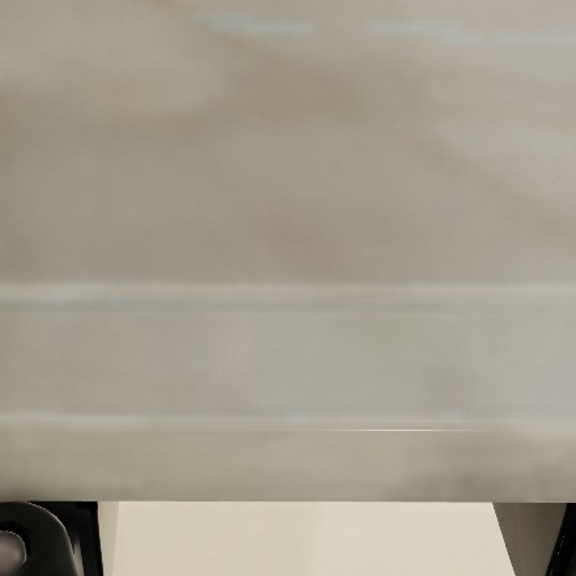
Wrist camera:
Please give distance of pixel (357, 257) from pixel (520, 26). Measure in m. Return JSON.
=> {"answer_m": 0.055}
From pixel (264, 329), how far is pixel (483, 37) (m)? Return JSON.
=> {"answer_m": 0.061}
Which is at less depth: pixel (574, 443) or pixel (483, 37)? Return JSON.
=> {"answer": "pixel (574, 443)"}
